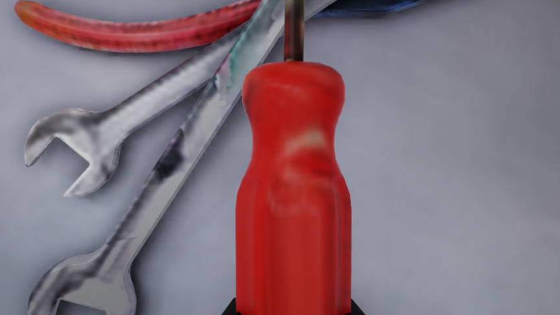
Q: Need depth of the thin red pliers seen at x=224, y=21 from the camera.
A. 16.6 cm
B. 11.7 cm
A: A. 16.6 cm
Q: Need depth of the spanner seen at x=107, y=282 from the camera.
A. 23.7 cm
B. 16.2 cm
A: B. 16.2 cm
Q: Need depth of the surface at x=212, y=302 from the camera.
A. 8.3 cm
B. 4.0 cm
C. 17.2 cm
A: C. 17.2 cm
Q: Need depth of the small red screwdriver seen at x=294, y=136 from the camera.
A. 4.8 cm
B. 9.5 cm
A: B. 9.5 cm
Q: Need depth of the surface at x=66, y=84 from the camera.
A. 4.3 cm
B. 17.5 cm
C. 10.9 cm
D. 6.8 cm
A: B. 17.5 cm
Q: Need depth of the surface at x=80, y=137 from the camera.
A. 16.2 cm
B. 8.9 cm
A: A. 16.2 cm
